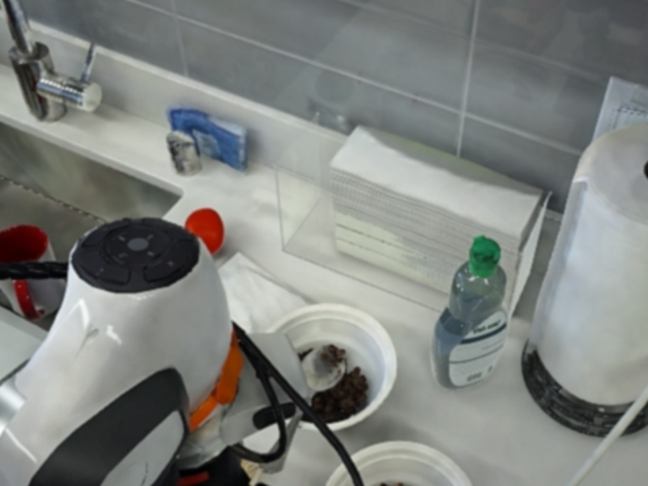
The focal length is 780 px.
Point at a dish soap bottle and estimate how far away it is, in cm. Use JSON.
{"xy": [471, 347], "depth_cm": 81.9}
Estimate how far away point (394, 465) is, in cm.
79.3
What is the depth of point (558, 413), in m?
0.879
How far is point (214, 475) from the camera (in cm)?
56.4
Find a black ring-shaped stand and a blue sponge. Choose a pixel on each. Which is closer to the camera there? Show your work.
Black ring-shaped stand: pixel (597, 421), depth ≈ 84.7 cm
Blue sponge: pixel (223, 134), depth ≈ 107.5 cm
Depths: 84.7 < 107.5
Closer to the camera: black ring-shaped stand
